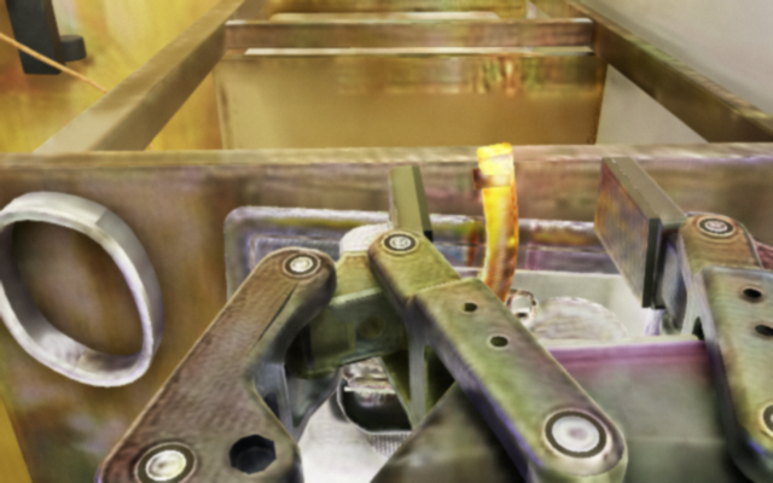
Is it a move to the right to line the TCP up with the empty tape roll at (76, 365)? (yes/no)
No.
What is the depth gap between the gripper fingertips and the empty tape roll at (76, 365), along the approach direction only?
About 49 mm.
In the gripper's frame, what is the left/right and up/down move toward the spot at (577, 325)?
38 mm right; 68 mm down.
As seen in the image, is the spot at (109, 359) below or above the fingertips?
Below.
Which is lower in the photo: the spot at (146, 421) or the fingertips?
The spot at (146, 421).
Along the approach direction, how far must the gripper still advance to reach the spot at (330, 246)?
About 34 mm.
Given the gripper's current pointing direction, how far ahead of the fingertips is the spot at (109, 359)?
About 57 mm.
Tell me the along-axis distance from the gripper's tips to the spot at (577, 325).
About 35 mm.
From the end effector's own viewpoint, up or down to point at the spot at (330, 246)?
Down.
